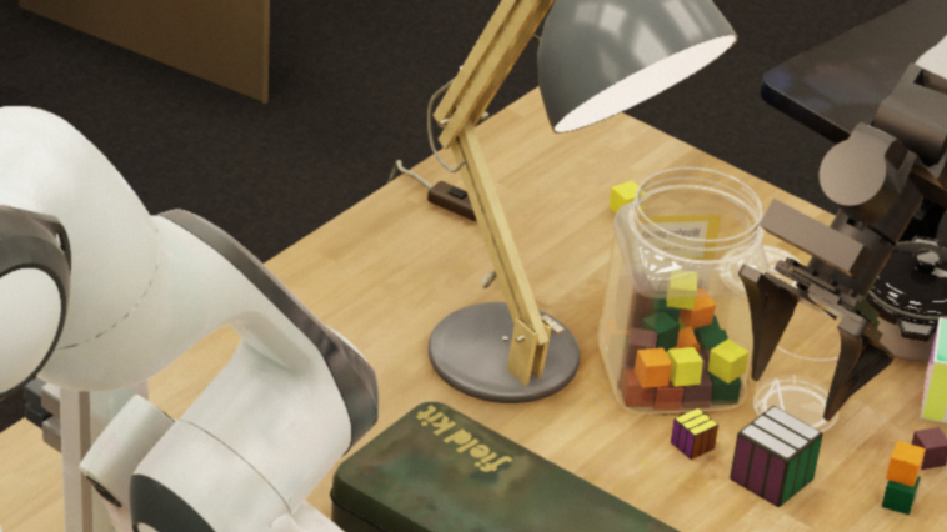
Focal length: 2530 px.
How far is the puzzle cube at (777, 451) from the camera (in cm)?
221.0
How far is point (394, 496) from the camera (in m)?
2.08
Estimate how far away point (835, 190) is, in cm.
206.9
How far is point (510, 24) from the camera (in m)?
2.09
